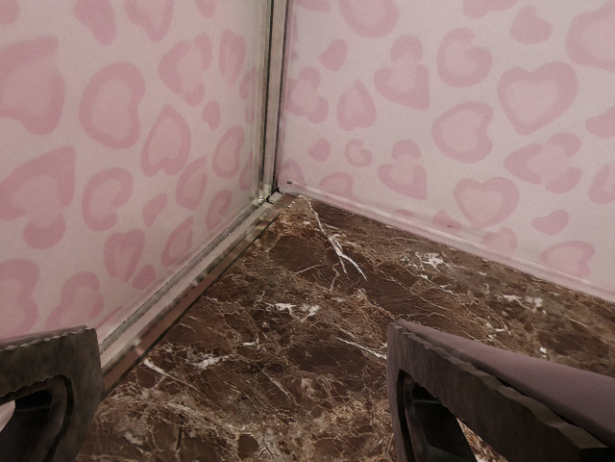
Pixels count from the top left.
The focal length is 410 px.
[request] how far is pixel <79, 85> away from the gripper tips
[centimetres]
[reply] 30.4 cm
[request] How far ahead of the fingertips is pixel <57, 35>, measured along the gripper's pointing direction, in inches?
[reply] 9.1 in
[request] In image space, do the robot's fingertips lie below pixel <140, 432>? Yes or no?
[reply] no
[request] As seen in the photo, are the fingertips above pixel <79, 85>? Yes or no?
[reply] no
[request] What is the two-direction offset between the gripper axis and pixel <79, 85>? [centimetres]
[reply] left: 15.7 cm, up: 7.2 cm
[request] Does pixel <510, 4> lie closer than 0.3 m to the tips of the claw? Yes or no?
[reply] no
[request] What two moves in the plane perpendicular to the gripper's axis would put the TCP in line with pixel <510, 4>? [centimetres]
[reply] right: 20.8 cm, up: 15.5 cm
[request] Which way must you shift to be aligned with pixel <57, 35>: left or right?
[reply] left
